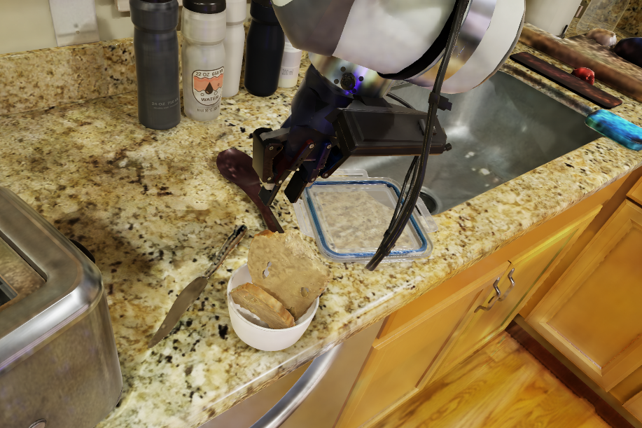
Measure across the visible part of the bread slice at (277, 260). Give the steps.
Actual size ≈ 10.0 cm
Opposite edges: (253, 237), (317, 297)
Size in the image = √((317 - 253)² + (297 - 237)²) = 88 px
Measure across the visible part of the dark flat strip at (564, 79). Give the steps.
Actual size ≈ 29.5 cm
Opposite edges: (513, 53), (616, 106)
Size in the image = √((616 - 513)² + (106 - 53)²) = 116 px
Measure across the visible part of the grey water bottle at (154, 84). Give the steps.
Actual size ≈ 21.2 cm
Opposite edges: (153, 2), (156, 130)
Size in the image = √((156 - 153)² + (130 - 2)²) = 128 px
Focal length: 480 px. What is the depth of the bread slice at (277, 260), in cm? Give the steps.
Depth = focal length × actual size / size in the image = 480 × 10.0 / 88 = 54.5 cm
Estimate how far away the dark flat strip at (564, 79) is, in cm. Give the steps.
Depth = focal length × actual size / size in the image = 480 × 29.5 / 116 = 122.1 cm
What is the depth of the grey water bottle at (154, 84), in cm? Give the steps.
Depth = focal length × actual size / size in the image = 480 × 21.2 / 128 = 79.5 cm
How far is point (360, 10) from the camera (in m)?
0.282
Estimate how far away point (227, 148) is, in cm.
83.4
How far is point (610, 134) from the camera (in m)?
1.045
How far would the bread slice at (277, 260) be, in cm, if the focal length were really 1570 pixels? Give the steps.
Depth = focal length × actual size / size in the image = 1570 × 10.0 / 88 = 178.4 cm
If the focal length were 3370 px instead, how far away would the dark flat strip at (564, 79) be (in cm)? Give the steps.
Depth = focal length × actual size / size in the image = 3370 × 29.5 / 116 = 857.0 cm
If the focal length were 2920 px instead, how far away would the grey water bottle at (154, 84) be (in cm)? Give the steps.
Depth = focal length × actual size / size in the image = 2920 × 21.2 / 128 = 483.6 cm
